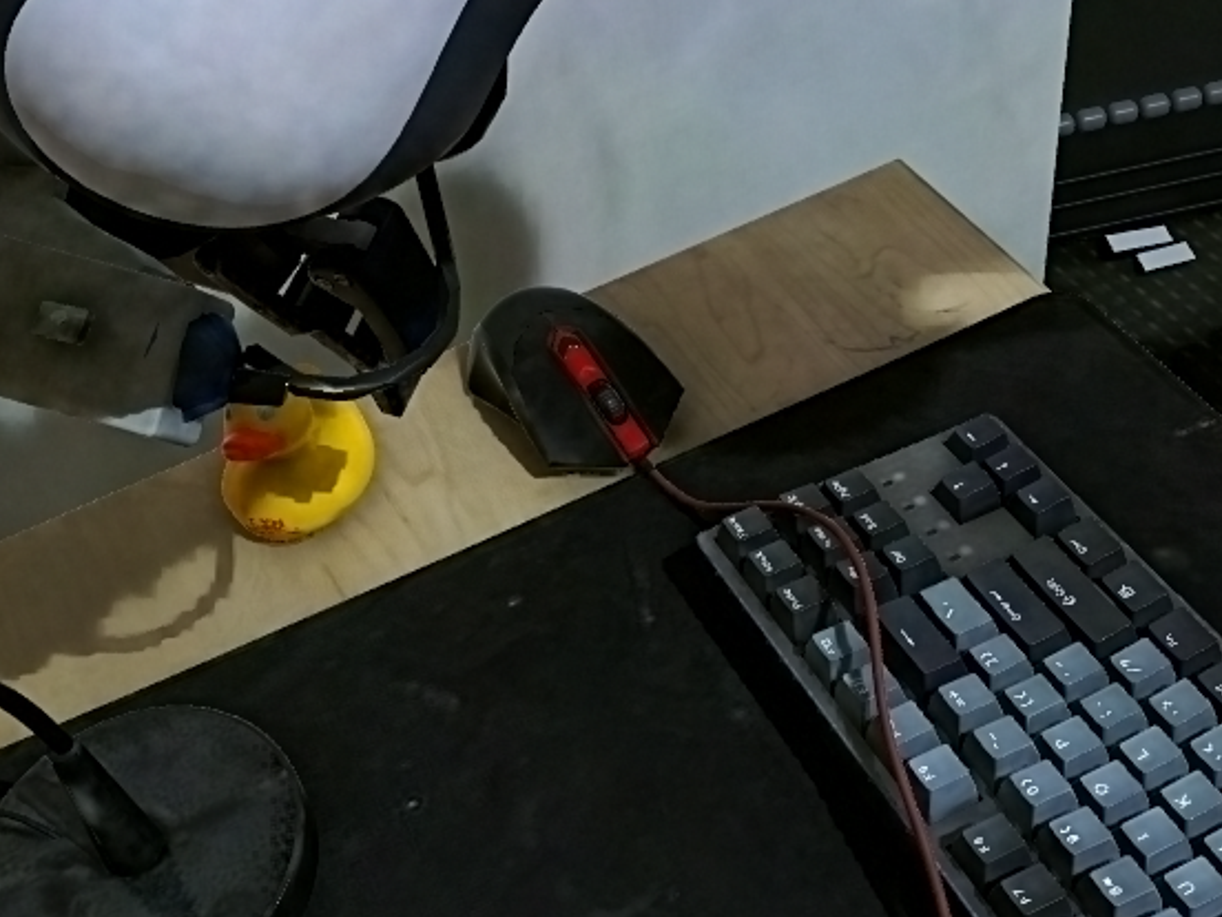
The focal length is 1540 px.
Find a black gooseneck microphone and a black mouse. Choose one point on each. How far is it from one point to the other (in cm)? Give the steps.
Black gooseneck microphone: pixel (211, 891), depth ≈ 51.0 cm
Black mouse: pixel (627, 402), depth ≈ 63.2 cm
Offset across the image ≈ 22.3 cm
Depth offset = 63.2 - 51.0 = 12.2 cm
Straight-line distance = √(offset across the image² + depth offset²) = √(22.3² + 12.2²) = 25.4 cm
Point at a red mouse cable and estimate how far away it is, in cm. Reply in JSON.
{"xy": [935, 880], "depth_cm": 46.4}
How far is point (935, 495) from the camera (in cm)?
57.2
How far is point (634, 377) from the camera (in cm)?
64.0
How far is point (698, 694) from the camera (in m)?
0.556
